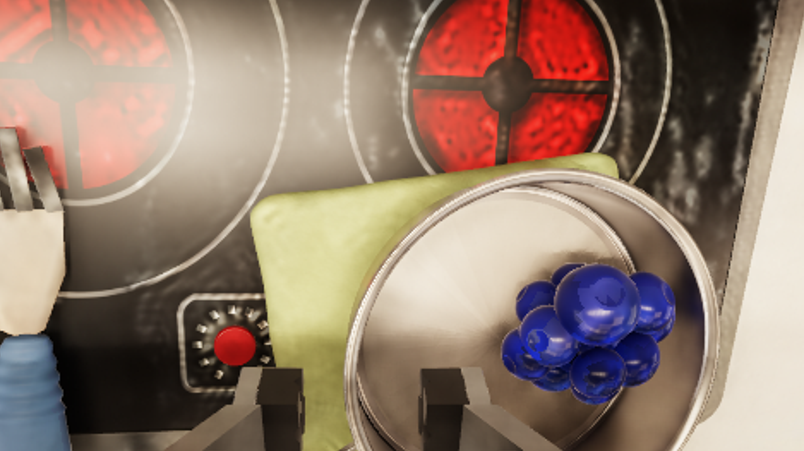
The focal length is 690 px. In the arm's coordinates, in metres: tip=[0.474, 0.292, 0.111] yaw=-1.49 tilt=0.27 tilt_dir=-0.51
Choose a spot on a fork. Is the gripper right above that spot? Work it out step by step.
Fork: pixel (0, 271)
Where the gripper would land: (349, 356)
Gap right in the image ≈ -0.089 m
Gap up in the image ≈ 0.026 m
Image right, in the arm's axes = (cos(yaw), sin(yaw)) = (cos(-1.49), sin(-1.49)) = (0.081, -0.997)
Image up, in the arm's axes = (-sin(yaw), cos(yaw)) = (0.997, 0.081)
Move = gap right · image right + gap up · image up = -0.089 · (0.081, -0.997) + 0.026 · (0.997, 0.081) = (0.019, 0.091) m
Goal = tip + move = (0.474, 0.292) + (0.019, 0.091) = (0.493, 0.383) m
Distance to move = √(0.019² + 0.091²) = 0.093 m
Lined up (within 0.02 m)? 0.093 ≥ 0.02, so no
